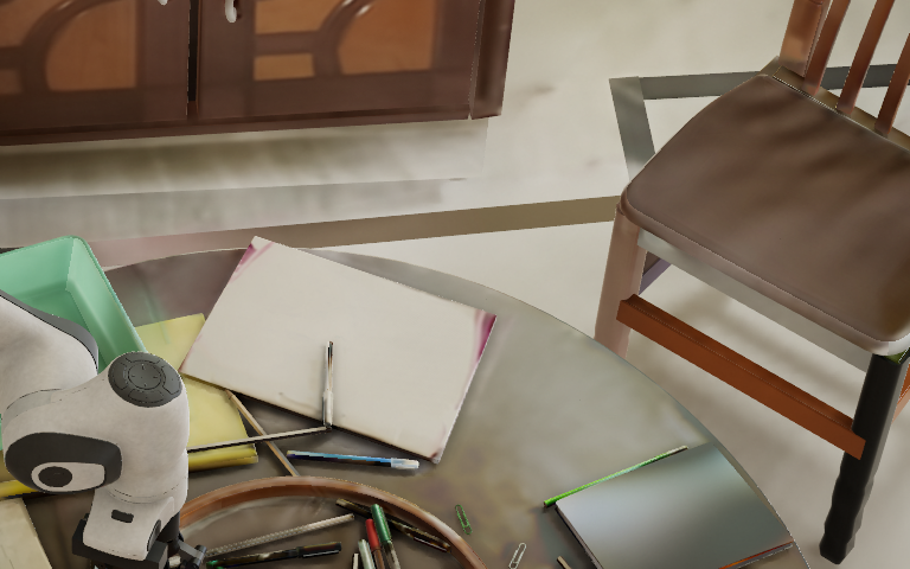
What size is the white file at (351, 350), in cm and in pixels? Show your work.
Actual size: about 30.6 cm
Opposite edges: (215, 303), (467, 390)
Size in the image = sqrt((467 - 215)^2 + (390 - 303)^2) = 267 px
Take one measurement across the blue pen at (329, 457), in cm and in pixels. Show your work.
Actual size: about 11.5 cm
Opposite edges: (286, 454), (390, 463)
Size in the image = sqrt((390 - 286)^2 + (463 - 454)^2) = 104 px
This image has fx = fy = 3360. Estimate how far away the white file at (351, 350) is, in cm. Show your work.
Distance from the camera = focal length * actual size / size in the image = 3360 * 30.6 / 267 = 385.1 cm
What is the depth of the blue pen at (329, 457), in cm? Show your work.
Distance from the camera = focal length * actual size / size in the image = 3360 * 11.5 / 104 = 371.5 cm
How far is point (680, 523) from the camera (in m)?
3.657
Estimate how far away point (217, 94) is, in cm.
474.0
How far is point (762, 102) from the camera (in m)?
4.465
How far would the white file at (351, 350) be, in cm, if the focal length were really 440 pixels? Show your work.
Distance from the camera = focal length * actual size / size in the image = 440 * 30.6 / 267 = 50.4 cm
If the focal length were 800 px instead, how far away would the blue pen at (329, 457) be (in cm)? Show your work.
Distance from the camera = focal length * actual size / size in the image = 800 * 11.5 / 104 = 88.5 cm
